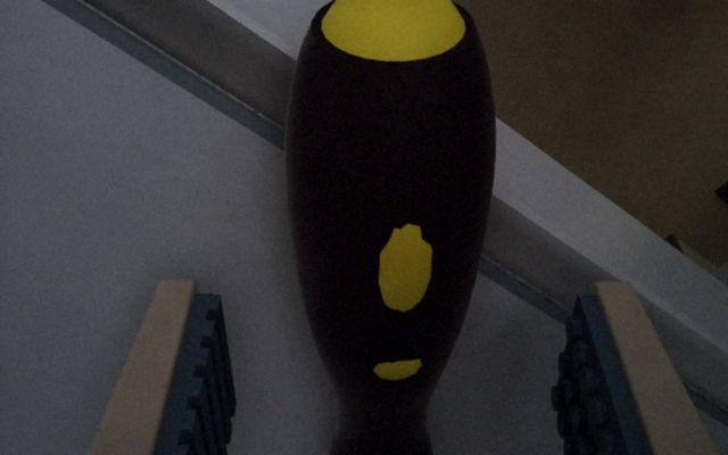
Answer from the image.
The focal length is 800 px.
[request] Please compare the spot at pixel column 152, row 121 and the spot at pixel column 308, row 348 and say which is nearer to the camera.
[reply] the spot at pixel column 152, row 121
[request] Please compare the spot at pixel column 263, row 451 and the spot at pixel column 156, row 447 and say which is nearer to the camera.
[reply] the spot at pixel column 156, row 447
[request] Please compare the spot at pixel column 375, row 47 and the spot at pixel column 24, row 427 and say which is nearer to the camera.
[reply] the spot at pixel column 375, row 47
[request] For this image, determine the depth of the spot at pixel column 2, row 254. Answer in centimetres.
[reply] 11.3 centimeters
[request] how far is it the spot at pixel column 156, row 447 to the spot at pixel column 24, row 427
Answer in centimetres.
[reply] 7.4 centimeters
